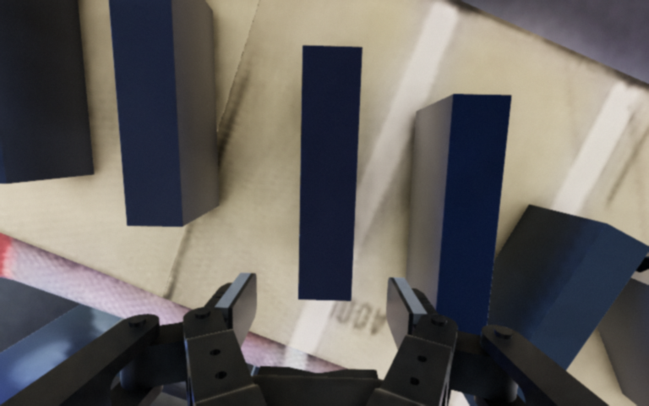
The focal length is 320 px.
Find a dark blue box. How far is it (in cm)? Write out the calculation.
Pixel: (331, 256)
Edge pixels: (322, 300), (332, 45)
Apparent size = sqrt((332 - 322)^2 + (300 - 45)^2) = 255 px
Real size ≈ 15.4 cm
Distance = focal length * real size / apparent size = 320 * 15.4 / 255 = 19.3 cm
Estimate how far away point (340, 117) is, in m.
0.19
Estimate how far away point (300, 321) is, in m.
0.29
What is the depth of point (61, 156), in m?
0.23
